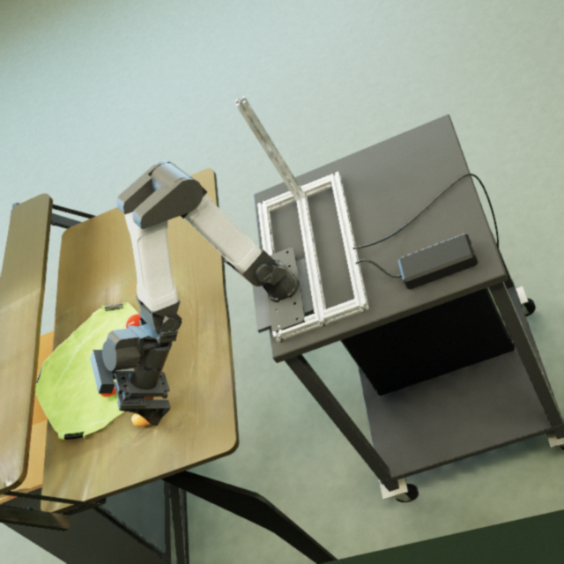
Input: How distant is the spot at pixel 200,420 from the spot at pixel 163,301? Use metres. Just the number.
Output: 0.29
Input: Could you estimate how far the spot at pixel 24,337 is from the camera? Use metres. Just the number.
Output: 1.98
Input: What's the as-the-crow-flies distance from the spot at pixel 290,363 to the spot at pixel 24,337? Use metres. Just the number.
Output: 0.59
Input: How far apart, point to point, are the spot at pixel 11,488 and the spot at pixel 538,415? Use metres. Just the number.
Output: 1.18
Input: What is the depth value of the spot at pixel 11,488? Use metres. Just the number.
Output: 1.75
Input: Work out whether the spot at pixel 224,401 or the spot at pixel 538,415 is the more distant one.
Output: spot at pixel 538,415
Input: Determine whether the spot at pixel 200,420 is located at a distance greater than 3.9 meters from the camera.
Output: nope
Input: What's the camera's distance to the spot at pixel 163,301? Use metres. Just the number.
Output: 1.65
